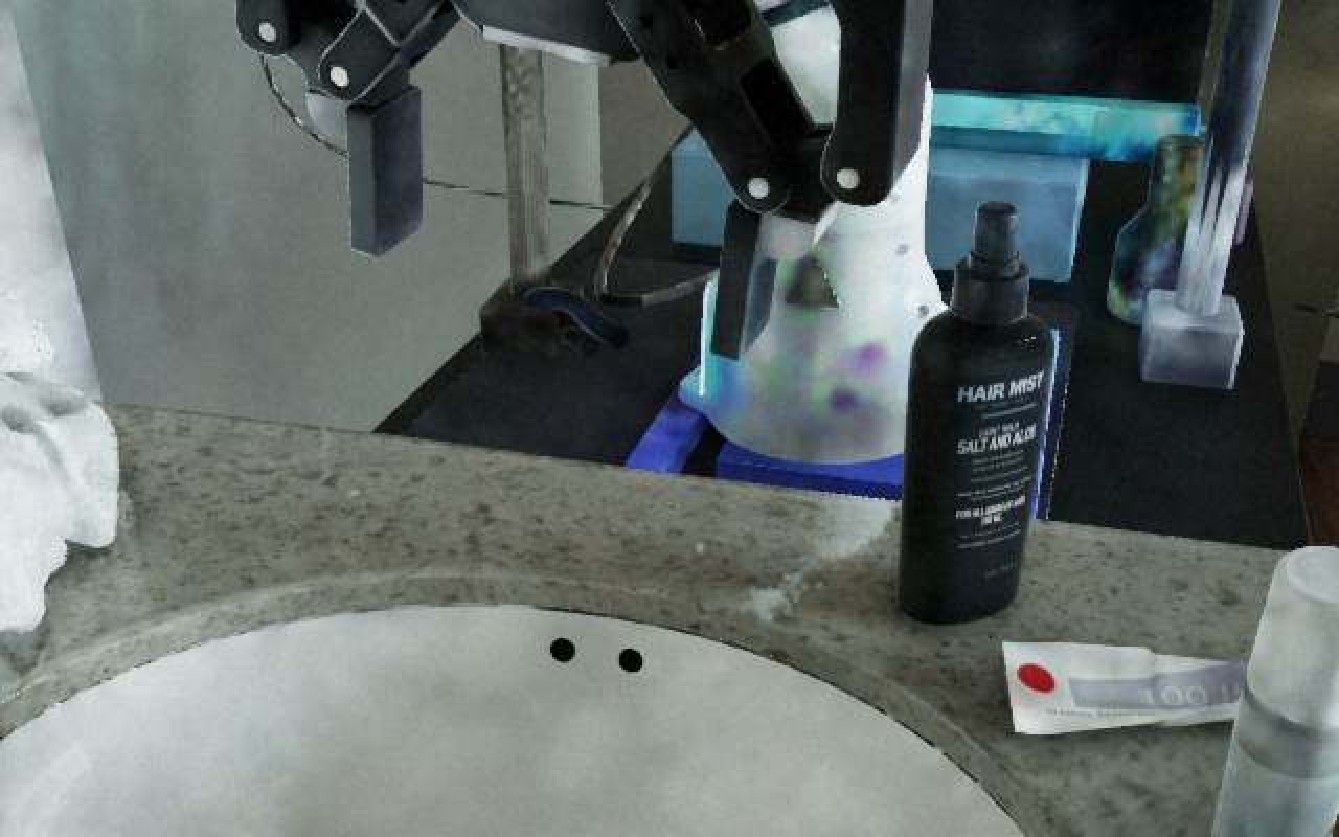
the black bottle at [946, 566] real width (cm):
5.4
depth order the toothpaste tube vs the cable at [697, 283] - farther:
cable
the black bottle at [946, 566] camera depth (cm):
55.4
